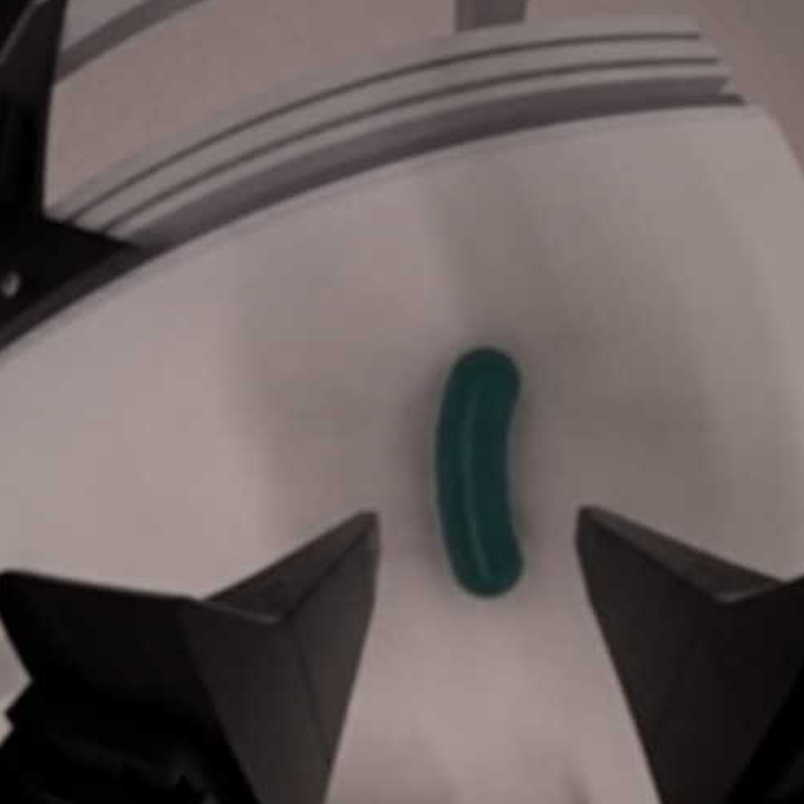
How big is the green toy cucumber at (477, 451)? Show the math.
True size: about 7.2 cm
Endpoints: (477, 346), (479, 598)
Apparent size = sqrt((479 - 477)^2 + (598 - 346)^2) = 252 px
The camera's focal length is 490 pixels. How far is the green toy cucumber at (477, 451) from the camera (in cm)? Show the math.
Depth = focal length * true size / apparent size = 490 * 7.2 / 252 = 14.0 cm
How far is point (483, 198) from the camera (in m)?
0.157
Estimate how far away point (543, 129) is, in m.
0.157
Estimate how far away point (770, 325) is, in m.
0.151
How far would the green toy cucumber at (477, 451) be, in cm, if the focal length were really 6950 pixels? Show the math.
Depth = focal length * true size / apparent size = 6950 * 7.2 / 252 = 198.6 cm
